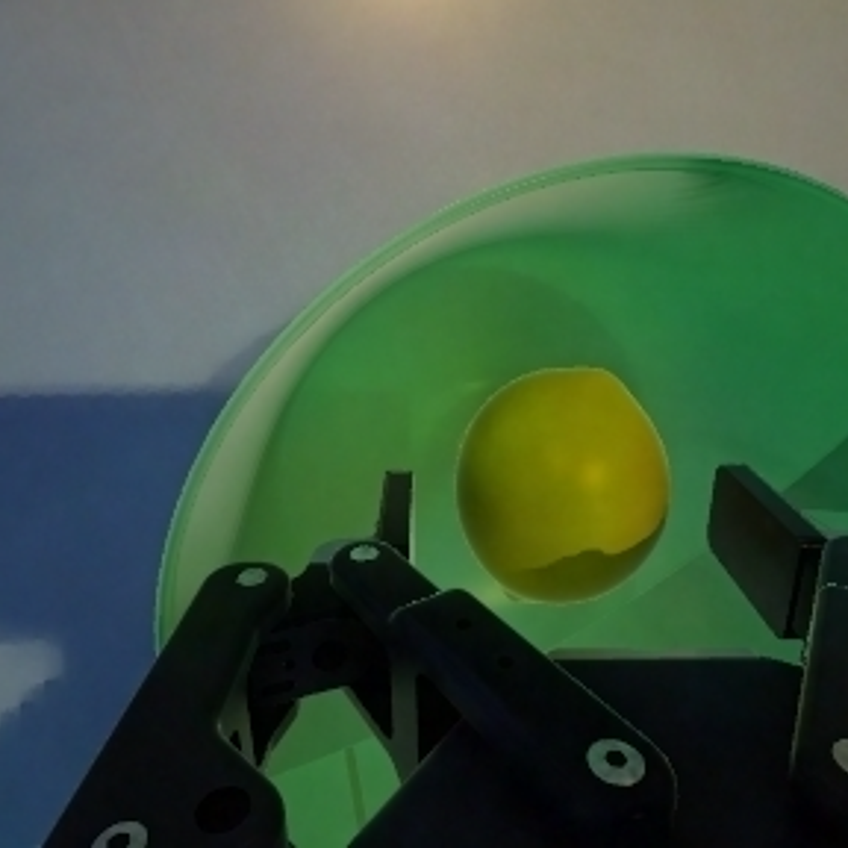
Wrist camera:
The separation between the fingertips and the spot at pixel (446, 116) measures 3.8 inches.
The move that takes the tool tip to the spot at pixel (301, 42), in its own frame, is 2.4 inches to the left, 4.0 inches up and 0.7 inches forward.
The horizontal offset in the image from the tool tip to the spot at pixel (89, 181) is 4.3 inches to the left.
